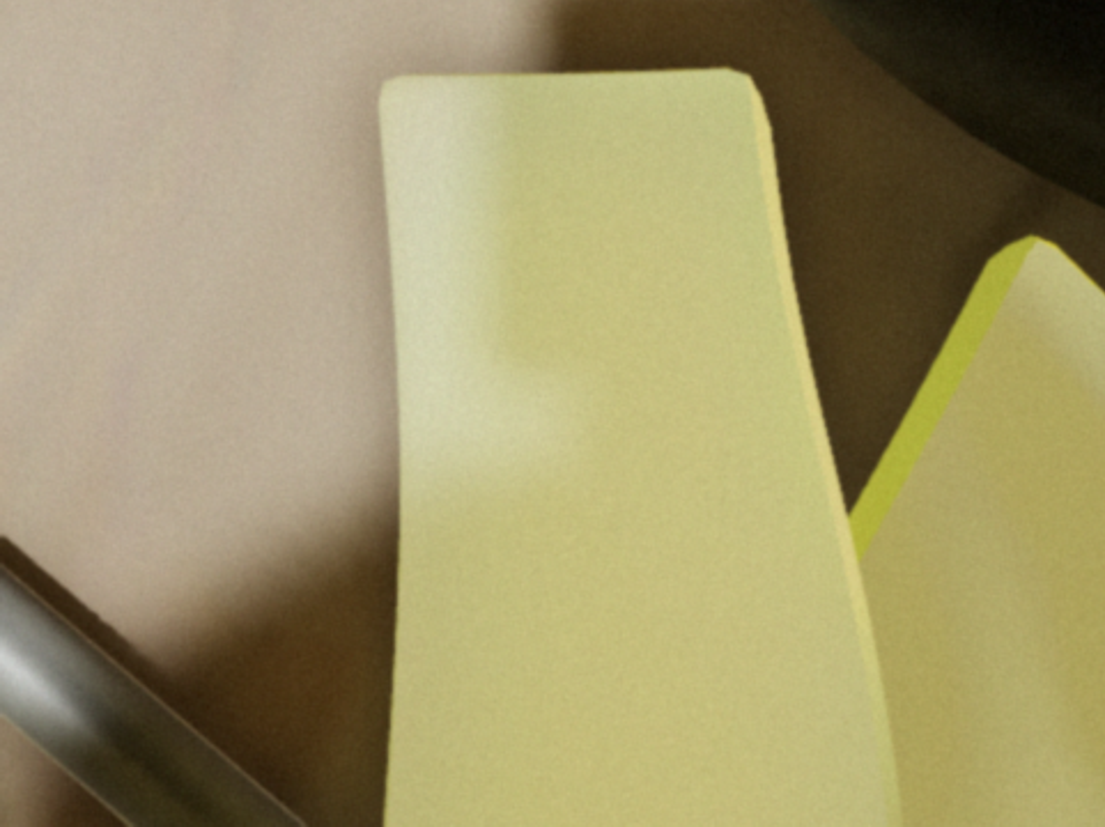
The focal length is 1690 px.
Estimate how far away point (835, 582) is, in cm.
9.5
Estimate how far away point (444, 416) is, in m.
0.097
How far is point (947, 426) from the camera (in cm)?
10.7
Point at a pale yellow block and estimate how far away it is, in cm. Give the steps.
Pixel: (678, 653)
Edges: (400, 450), (829, 447)
Span in the image = √((829 - 400)² + (450 - 447)²) = 429 px
Physical span ≈ 2.5 cm
Depth = focal length × physical span / span in the image = 1690 × 2.5 / 429 = 9.8 cm
